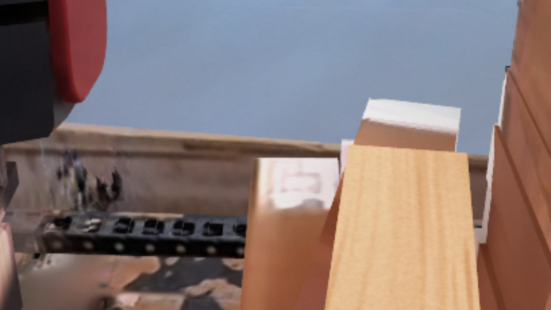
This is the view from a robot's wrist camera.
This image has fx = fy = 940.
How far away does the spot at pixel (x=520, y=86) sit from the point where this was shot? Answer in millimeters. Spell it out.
Three hundred seventy-one millimetres.

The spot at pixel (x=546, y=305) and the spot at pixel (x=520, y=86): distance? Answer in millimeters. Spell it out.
Ninety-five millimetres.

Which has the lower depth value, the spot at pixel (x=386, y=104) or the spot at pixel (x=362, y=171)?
The spot at pixel (x=362, y=171).

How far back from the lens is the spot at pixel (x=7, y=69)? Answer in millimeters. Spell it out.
One hundred thirty-five millimetres.

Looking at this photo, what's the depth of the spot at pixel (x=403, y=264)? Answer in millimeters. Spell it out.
Two hundred seventy-one millimetres.

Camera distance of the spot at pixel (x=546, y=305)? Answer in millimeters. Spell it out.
Three hundred nineteen millimetres.

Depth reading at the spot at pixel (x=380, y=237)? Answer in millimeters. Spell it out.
Two hundred eighty-two millimetres.

